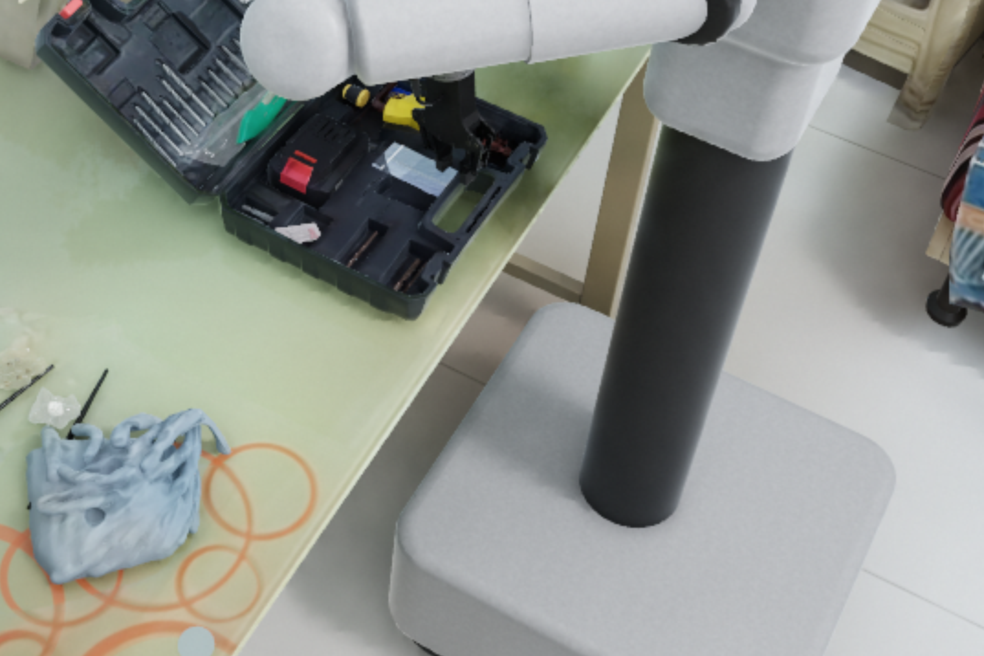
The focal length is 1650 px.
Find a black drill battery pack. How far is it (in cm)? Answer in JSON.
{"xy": [328, 140], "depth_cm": 174.9}
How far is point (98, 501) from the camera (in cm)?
144.4
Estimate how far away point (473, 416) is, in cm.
216.2
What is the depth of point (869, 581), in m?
2.291
